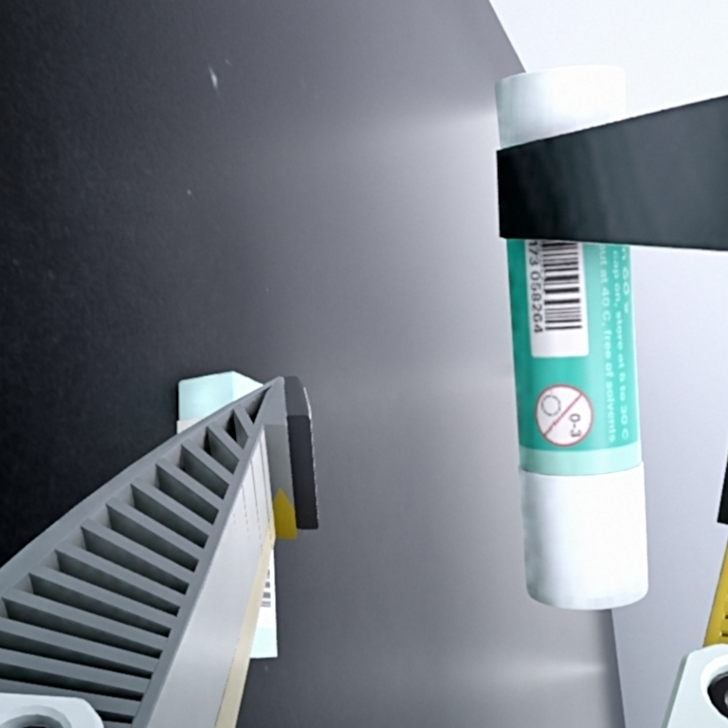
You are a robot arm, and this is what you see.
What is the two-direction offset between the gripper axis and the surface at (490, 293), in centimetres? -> right by 4 cm; down by 17 cm
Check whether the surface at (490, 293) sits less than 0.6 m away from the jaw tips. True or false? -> true
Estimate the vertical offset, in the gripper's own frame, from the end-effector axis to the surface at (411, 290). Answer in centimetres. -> down by 12 cm
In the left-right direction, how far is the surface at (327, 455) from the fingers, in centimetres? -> left by 3 cm
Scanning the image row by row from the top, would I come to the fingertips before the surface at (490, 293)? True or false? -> false
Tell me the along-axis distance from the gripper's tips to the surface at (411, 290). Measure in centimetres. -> 25 cm
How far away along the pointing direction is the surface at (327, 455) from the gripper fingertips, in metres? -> 0.14 m
